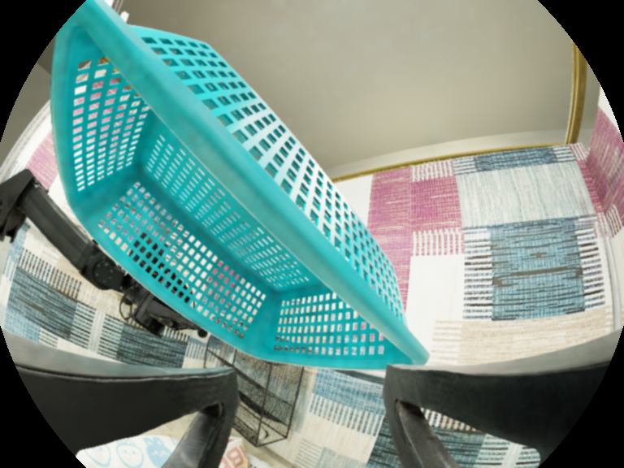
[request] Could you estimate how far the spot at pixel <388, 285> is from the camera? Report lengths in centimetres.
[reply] 16.9
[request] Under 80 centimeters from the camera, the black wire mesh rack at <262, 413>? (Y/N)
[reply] Y
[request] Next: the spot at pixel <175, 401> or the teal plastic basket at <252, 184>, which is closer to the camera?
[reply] spot at pixel <175, 401>
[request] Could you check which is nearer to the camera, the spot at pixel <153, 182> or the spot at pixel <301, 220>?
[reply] spot at pixel <301, 220>
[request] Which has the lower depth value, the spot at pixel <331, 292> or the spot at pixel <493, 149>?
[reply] spot at pixel <331, 292>
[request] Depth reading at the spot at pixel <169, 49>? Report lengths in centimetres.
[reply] 6.8
